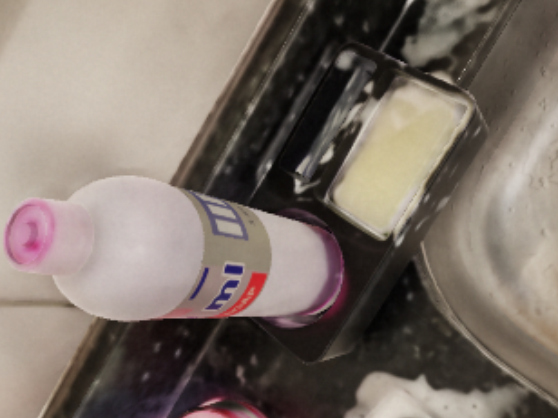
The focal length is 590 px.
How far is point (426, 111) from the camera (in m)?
0.39
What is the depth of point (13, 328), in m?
0.36
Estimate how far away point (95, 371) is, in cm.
40.0
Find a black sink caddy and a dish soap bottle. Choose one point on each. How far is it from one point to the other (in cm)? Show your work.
Black sink caddy: at (343, 324), depth ≈ 37.8 cm
Dish soap bottle: at (138, 223), depth ≈ 23.7 cm
Offset across the image ≈ 12.1 cm
Depth offset = 37.8 - 23.7 = 14.1 cm
Distance = sqrt(offset across the image^2 + depth offset^2) = sqrt(12.1^2 + 14.1^2) = 18.6 cm
